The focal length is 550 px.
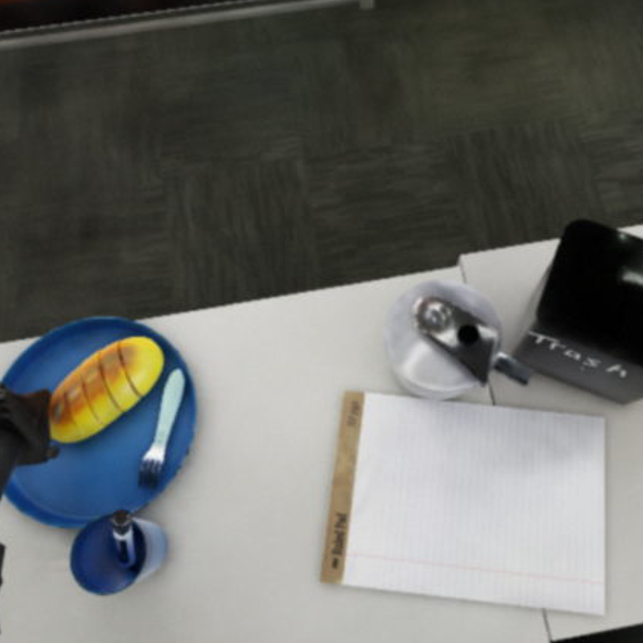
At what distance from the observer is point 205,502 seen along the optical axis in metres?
0.643

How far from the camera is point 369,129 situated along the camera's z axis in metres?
2.045

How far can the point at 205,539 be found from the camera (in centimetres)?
63.0

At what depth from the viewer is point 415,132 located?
202.1 centimetres

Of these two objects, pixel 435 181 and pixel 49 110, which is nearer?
pixel 435 181

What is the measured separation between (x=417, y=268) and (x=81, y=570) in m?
1.460

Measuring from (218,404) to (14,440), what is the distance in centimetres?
20.7

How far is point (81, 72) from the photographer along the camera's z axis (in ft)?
7.396

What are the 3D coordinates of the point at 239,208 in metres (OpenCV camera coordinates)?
(-0.276, -0.388, 1.991)

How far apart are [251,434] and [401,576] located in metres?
0.236

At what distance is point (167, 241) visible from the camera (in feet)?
6.492

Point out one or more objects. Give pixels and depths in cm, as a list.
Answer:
- blue cup [95,538]: 59.2 cm
- pot [441,352]: 57.3 cm
- utensil [159,443]: 66.0 cm
- white notepad [466,527]: 59.5 cm

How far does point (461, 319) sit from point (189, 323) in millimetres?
344

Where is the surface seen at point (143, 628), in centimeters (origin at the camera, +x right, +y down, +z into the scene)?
(-19.1, 33.3, 60.7)

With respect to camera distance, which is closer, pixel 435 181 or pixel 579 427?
pixel 579 427

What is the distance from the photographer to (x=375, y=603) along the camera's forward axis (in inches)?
23.06

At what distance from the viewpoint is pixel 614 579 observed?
56.3cm
